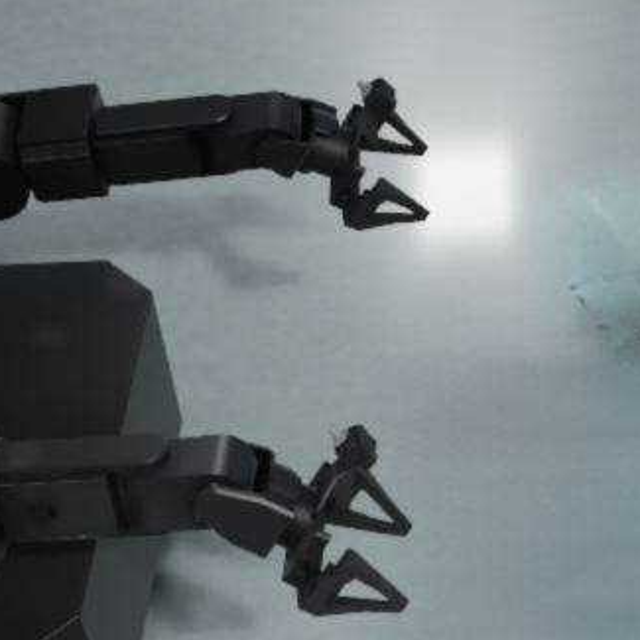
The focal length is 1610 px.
<question>Tell me how far into the scene the spot at (434,568) sits, measured from the camera.</question>
<answer>6.0 feet</answer>
<question>The spot at (461,264) closer than 20 feet to the lens?</question>
<answer>yes</answer>
<question>Could you estimate how far the spot at (603,349) is from the camera?</question>
<answer>6.8 feet</answer>
